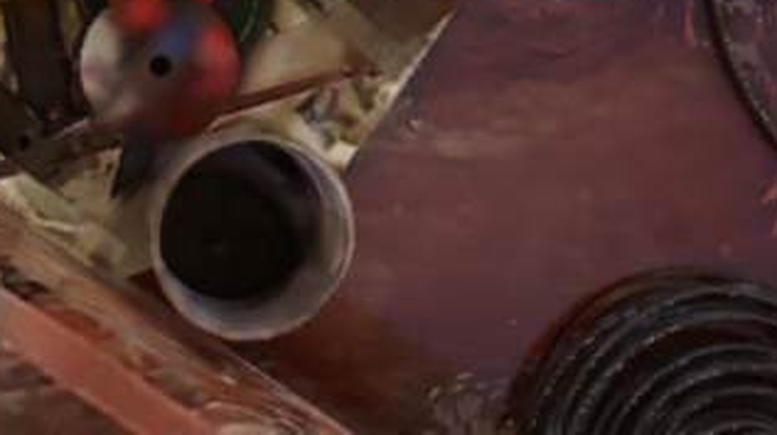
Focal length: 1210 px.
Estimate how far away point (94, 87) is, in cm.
76.1
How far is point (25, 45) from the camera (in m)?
0.753
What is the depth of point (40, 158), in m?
0.761
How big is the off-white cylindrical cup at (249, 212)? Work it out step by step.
Actual span ≈ 12.0 cm
Endpoints: (249, 130), (249, 339)
Span in the image = 339 - 130 = 209 px
